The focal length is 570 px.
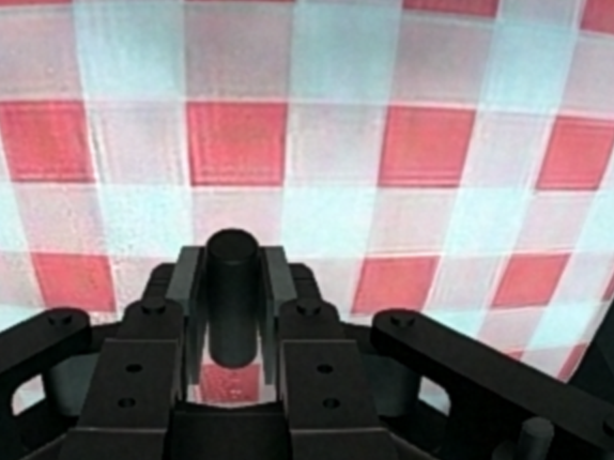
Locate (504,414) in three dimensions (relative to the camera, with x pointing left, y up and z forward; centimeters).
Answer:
(-3.2, -3.0, 8.6)

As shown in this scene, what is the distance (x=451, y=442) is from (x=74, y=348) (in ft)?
0.234

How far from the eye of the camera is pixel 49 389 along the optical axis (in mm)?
102

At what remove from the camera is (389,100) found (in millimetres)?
227

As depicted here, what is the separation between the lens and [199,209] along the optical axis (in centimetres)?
25.1

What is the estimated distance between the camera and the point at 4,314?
282 mm

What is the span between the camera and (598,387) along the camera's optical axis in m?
0.515

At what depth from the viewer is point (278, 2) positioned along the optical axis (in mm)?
196

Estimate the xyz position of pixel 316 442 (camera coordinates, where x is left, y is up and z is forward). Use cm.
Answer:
(-0.1, -2.5, 6.4)

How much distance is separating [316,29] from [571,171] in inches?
5.75

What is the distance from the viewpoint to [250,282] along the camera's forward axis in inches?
5.68

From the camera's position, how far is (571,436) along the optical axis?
0.076m

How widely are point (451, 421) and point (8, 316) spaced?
0.877ft

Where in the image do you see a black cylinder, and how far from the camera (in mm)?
[239, 271], 140 mm

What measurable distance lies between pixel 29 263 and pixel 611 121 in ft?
0.961
